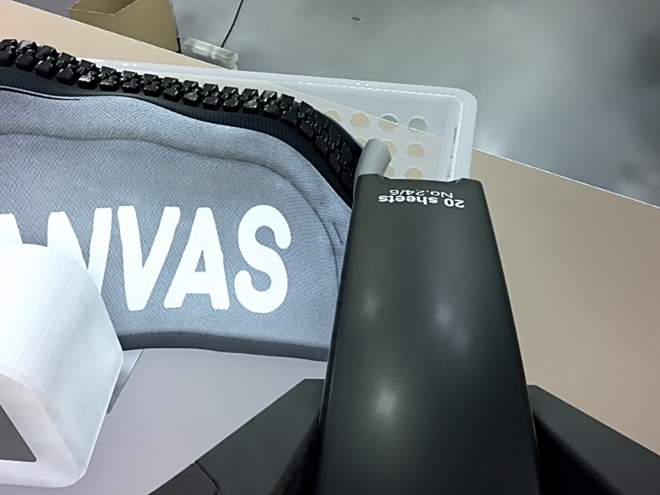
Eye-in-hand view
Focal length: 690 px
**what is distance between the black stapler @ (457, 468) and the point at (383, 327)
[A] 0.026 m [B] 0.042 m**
A

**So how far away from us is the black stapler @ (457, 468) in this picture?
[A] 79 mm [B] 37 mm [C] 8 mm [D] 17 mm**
A

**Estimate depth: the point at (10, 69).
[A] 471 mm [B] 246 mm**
B

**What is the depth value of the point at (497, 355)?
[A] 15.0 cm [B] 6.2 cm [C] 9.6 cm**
C

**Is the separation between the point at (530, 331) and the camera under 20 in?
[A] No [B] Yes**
B

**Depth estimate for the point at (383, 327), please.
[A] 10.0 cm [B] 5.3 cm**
A

